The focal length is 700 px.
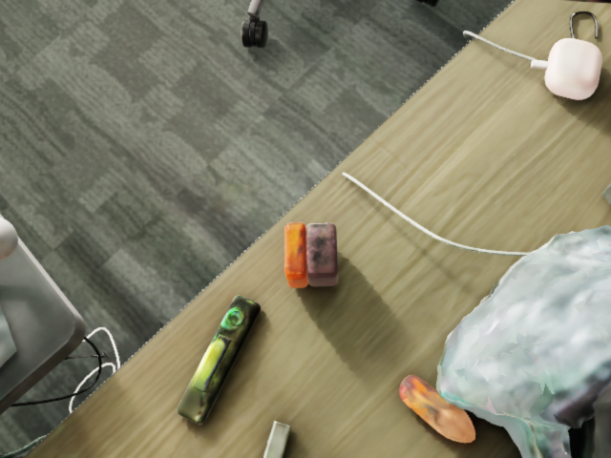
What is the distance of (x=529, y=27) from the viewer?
0.683 metres

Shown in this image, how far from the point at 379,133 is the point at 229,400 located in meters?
0.279

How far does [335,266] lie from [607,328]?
0.205 m

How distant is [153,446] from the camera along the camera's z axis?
0.580 metres

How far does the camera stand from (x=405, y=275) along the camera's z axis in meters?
0.610

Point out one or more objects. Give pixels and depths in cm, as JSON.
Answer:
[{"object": "two-tone block", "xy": [309, 262], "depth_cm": 56.7}, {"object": "crumpled plastic bag", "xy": [608, 326], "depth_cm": 48.7}, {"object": "dark green bar", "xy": [231, 346], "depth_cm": 59.0}, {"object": "pale pink case", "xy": [583, 66], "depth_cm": 63.6}]

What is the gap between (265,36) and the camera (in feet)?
4.937

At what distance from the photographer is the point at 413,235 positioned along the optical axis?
24.48 inches

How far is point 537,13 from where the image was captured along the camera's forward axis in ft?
2.255

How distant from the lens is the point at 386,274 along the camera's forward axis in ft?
2.008

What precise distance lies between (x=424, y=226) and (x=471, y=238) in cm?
4.2

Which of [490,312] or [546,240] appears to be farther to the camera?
[546,240]

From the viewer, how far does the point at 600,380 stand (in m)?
0.469

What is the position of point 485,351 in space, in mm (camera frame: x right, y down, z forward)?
(134, 92, 523)

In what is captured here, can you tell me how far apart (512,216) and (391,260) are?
0.374 ft

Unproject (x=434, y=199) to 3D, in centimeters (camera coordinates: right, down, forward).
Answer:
(11.7, -2.6, 63.1)

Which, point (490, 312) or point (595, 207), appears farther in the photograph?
point (595, 207)
